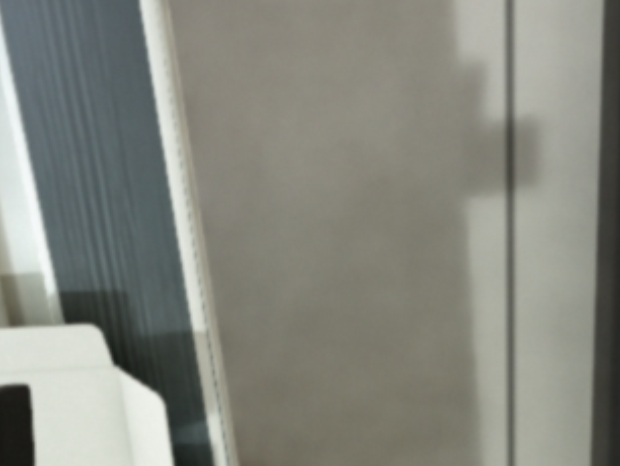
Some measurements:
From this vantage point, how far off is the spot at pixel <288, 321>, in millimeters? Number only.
579
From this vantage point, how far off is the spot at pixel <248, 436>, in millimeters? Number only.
605
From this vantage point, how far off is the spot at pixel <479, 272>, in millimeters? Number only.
573
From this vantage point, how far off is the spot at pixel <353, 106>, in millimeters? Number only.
536
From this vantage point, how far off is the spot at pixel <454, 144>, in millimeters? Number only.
546
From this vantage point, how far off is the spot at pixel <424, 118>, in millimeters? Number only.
540
